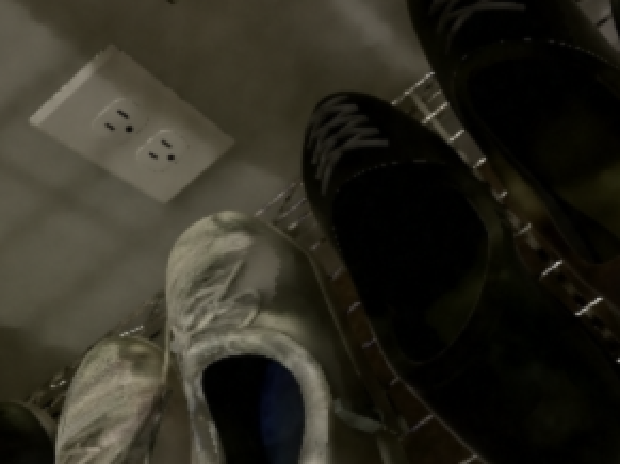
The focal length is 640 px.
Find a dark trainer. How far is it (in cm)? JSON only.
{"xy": [433, 337], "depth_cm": 33.8}
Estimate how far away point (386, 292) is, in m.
0.370
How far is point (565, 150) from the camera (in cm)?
33.6
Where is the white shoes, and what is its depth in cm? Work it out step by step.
Position in the image: (292, 433)
Edges: (187, 403), (372, 367)
Apparent size = √((372 − 187)² + (403 − 367)²) = 188 px
True size ≈ 10.5 cm
Depth = focal length × true size ÷ apparent size = 640 × 10.5 ÷ 188 = 35.7 cm
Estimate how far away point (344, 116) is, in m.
0.379
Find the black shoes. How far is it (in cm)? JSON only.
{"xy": [610, 130], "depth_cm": 33.0}
